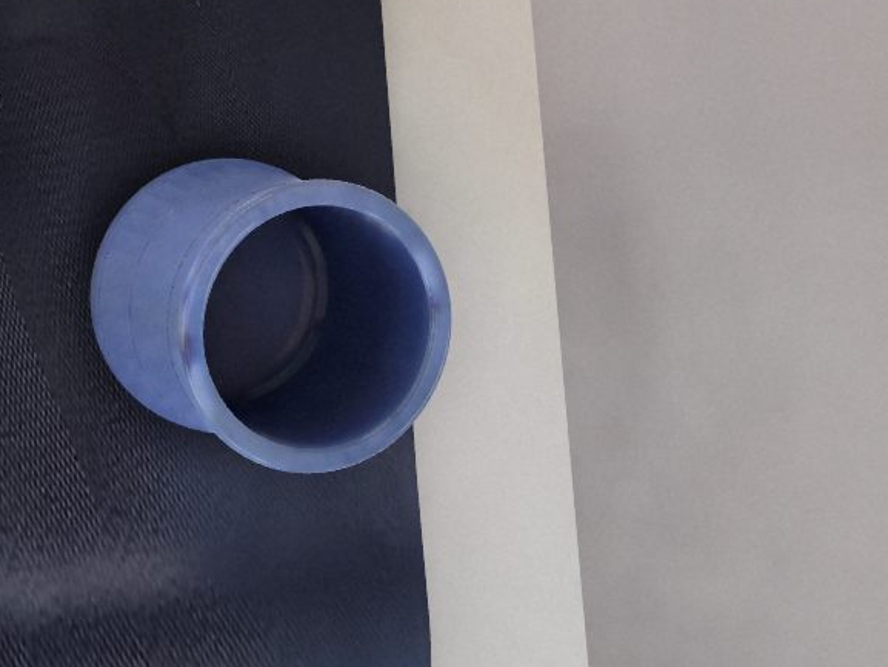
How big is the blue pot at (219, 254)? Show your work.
True size ~ 9.2 cm
Opposite edges: (109, 227), (436, 385)
Size in the image = sqrt((436 - 109)**2 + (385 - 227)**2) = 363 px
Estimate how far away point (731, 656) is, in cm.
62.8
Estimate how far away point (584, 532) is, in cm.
69.4
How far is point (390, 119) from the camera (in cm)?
66.6
